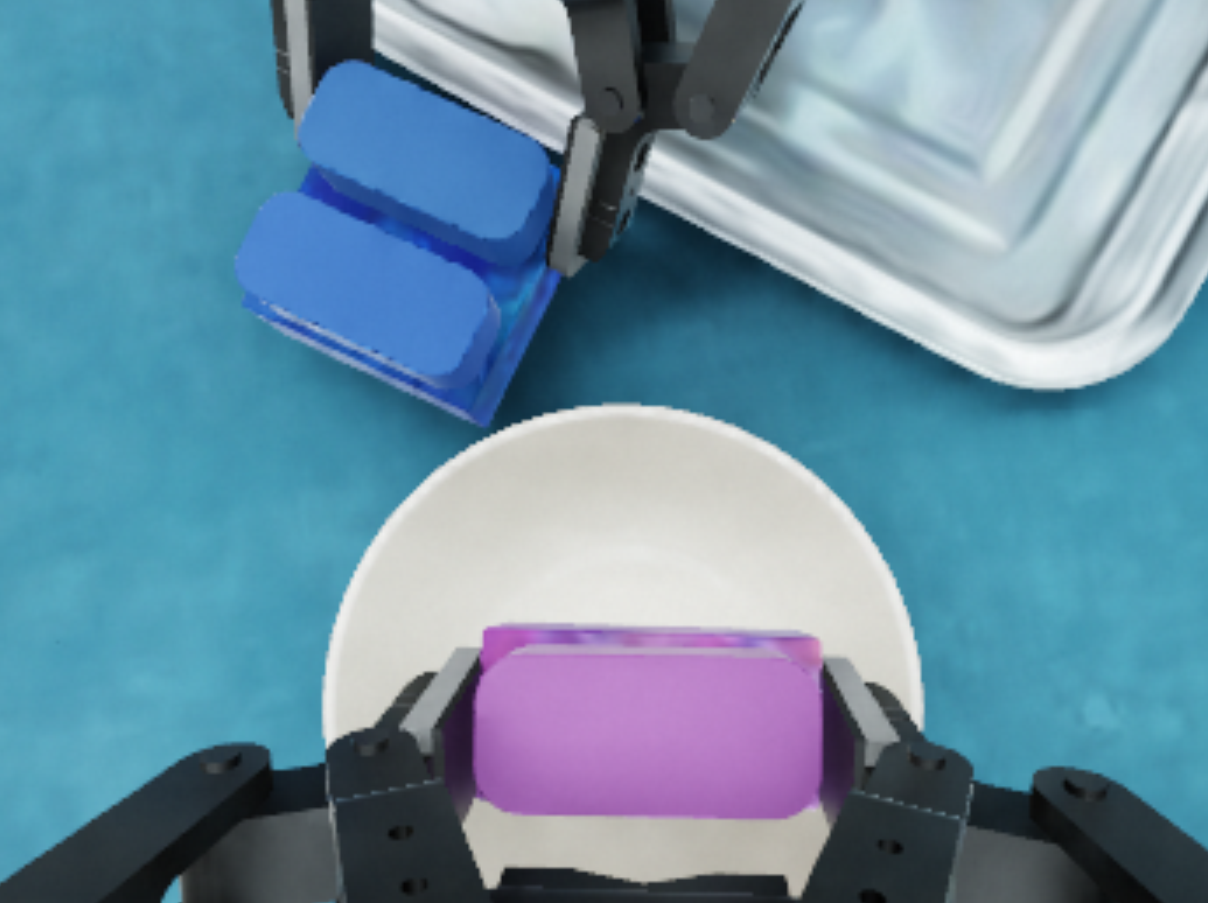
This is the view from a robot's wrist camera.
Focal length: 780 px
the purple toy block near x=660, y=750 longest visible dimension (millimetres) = 56
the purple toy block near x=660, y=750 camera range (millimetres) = 125
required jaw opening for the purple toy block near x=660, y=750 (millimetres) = 33
